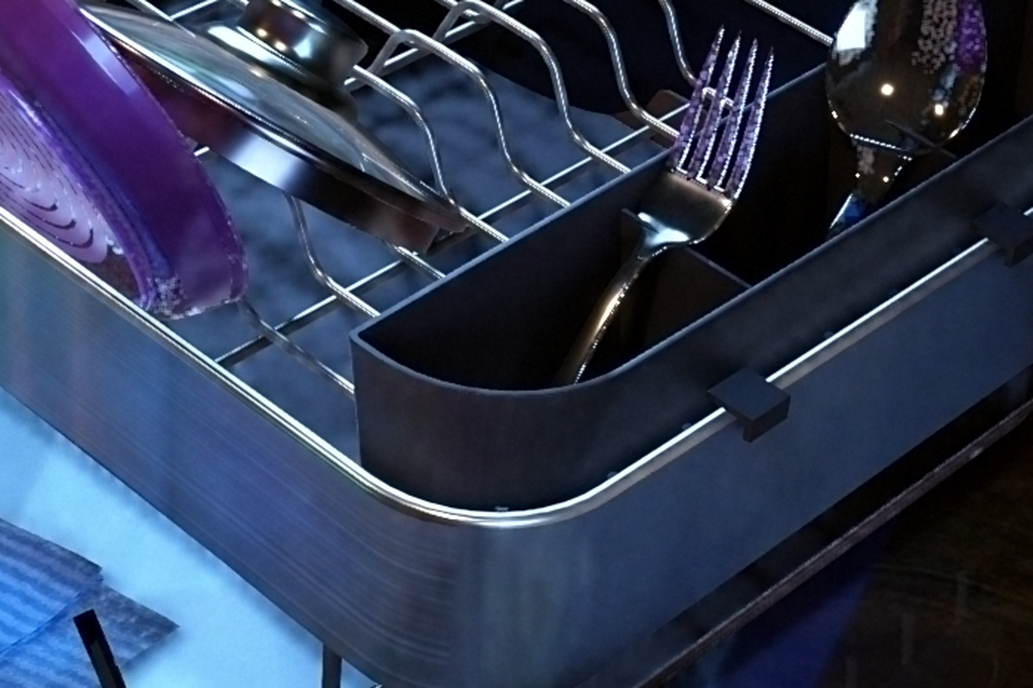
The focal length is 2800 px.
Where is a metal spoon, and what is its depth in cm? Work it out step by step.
Pixel: (884, 46)
Edges: (826, 91), (979, 97)
Span in pixels = √((979 − 826)² + (97 − 91)²) = 153 px
True span ≈ 4.6 cm
Depth = focal length × true span / span in pixels = 2800 × 4.6 / 153 = 84.2 cm
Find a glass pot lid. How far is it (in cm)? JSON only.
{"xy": [244, 90], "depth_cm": 85.5}
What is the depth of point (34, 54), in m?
0.71
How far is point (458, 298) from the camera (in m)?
0.75
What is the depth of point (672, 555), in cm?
77.4
